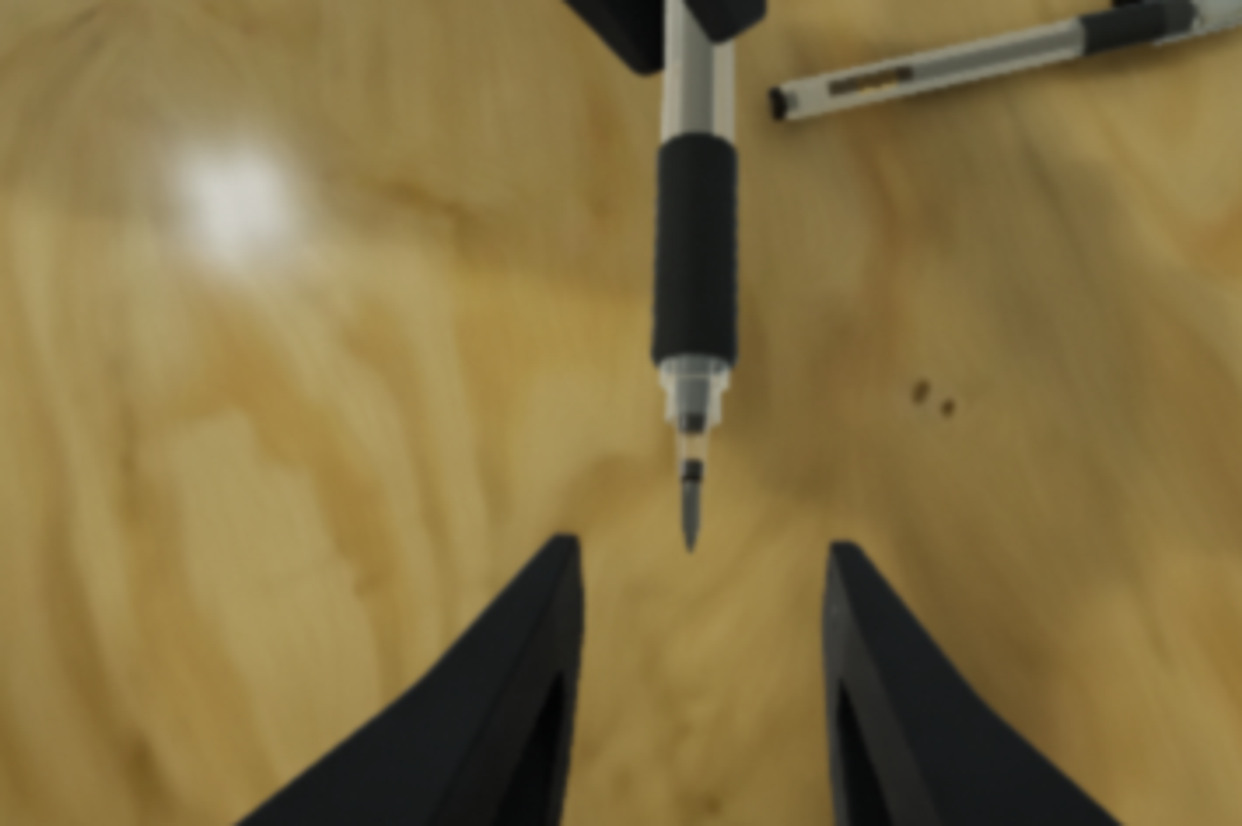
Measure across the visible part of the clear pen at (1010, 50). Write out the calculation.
Physical span ≈ 10.8 cm
Endpoints: (766, 103), (1164, 18)
Span in the image = √((1164 − 766)² + (103 − 18)²) = 407 px
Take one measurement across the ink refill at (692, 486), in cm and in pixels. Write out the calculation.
Physical span ≈ 1.6 cm
Endpoints: (692, 413), (692, 552)
Span in the image = 552 − 413 = 139 px
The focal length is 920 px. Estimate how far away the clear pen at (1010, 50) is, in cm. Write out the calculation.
Distance from the camera = focal length × physical span ÷ span in the image = 920 × 10.8 ÷ 407 = 24.4 cm
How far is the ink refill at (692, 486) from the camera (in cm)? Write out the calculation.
Distance from the camera = focal length × physical span ÷ span in the image = 920 × 1.6 ÷ 139 = 10.6 cm
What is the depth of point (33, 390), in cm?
22.8
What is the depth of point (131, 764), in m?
0.20
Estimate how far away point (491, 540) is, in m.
0.21
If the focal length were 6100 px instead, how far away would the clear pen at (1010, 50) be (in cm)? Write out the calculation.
Distance from the camera = focal length × physical span ÷ span in the image = 6100 × 10.8 ÷ 407 = 161.9 cm
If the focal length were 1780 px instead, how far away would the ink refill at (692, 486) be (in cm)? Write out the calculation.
Distance from the camera = focal length × physical span ÷ span in the image = 1780 × 1.6 ÷ 139 = 20.5 cm
